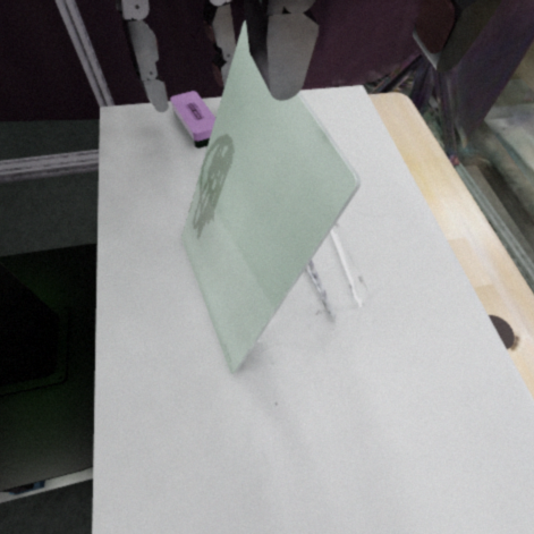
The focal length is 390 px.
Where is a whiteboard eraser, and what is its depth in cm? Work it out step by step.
Position in the image: (193, 120)
Opposite edges: (181, 126), (208, 108)
Apparent span = sqrt((208 - 181)^2 + (126 - 108)^2) = 32 px
True span ≈ 5.5 cm
Distance = focal length * true span / apparent span = 390 * 5.5 / 32 = 67.0 cm
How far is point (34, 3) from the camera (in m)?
1.224
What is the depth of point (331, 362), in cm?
47.8
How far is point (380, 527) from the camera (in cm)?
39.2
